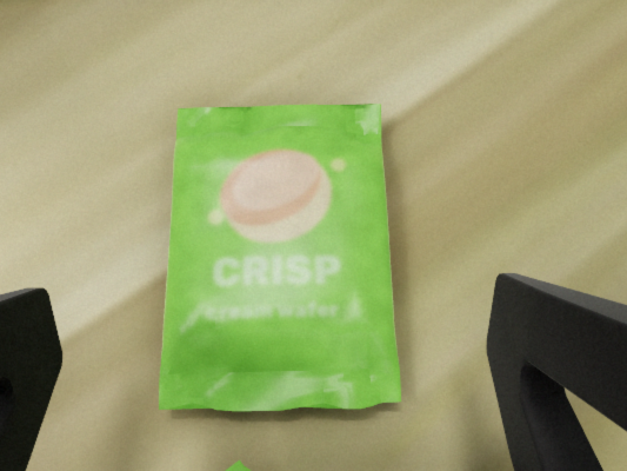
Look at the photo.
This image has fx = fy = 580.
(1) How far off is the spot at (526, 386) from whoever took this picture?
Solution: around 7.6 cm
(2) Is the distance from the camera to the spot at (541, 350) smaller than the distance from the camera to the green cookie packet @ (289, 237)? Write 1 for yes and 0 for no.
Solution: 1
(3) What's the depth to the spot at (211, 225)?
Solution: around 12.6 cm
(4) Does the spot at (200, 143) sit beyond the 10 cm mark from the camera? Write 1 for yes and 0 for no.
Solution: 1
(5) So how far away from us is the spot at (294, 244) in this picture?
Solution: around 12.4 cm
